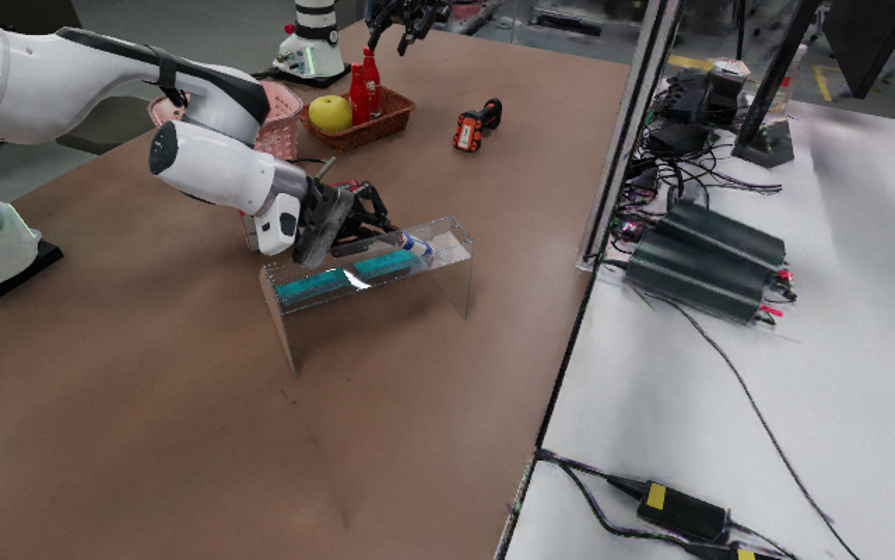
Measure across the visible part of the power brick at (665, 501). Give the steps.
Actual size ≈ 4.4 cm
Endpoints: (658, 520), (670, 488)
Size in the image = sqrt((670 - 658)^2 + (520 - 488)^2) = 34 px
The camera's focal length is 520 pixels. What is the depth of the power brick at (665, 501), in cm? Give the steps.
Depth = focal length * actual size / size in the image = 520 * 4.4 / 34 = 67.3 cm
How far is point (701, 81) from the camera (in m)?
1.650
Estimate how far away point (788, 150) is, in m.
1.450
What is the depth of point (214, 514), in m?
0.657
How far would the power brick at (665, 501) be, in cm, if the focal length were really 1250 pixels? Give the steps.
Depth = focal length * actual size / size in the image = 1250 * 4.4 / 34 = 161.8 cm
